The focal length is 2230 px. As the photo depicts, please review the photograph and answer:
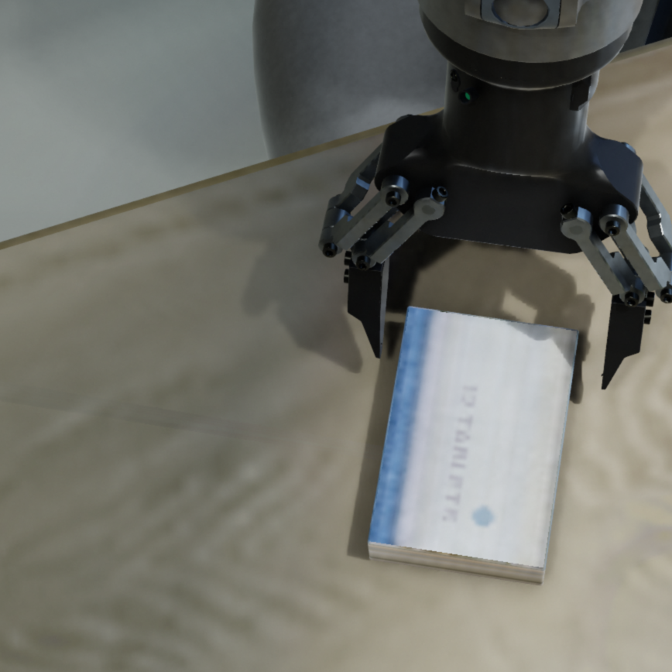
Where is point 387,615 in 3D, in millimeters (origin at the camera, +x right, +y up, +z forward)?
(20, -108, 861)

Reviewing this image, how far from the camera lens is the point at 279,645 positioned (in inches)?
33.83

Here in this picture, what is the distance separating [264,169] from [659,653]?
0.844 ft

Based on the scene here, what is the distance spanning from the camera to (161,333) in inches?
35.71

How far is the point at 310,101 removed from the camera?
4.743ft

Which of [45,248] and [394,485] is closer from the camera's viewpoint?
[394,485]

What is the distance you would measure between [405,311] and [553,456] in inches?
3.70

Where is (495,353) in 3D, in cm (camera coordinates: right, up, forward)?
(6.2, -0.7, 87.0)

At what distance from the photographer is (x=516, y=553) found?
2.760 feet

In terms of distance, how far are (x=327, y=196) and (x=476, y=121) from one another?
19.2cm

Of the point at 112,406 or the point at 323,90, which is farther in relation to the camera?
the point at 323,90

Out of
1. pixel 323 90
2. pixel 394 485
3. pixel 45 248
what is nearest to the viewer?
pixel 394 485

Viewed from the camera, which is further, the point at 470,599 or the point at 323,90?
the point at 323,90

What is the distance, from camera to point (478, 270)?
910mm

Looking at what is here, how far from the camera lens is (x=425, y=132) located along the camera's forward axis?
0.776 meters

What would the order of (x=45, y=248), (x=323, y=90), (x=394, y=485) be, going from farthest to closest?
1. (x=323, y=90)
2. (x=45, y=248)
3. (x=394, y=485)

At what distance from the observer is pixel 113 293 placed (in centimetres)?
91.4

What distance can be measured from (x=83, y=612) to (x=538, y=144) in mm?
270

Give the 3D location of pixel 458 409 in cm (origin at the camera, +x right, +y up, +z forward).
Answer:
(4.8, -2.8, 86.2)

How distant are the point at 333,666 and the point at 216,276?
0.556 feet

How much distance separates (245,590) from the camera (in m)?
0.868

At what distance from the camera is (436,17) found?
70.3cm
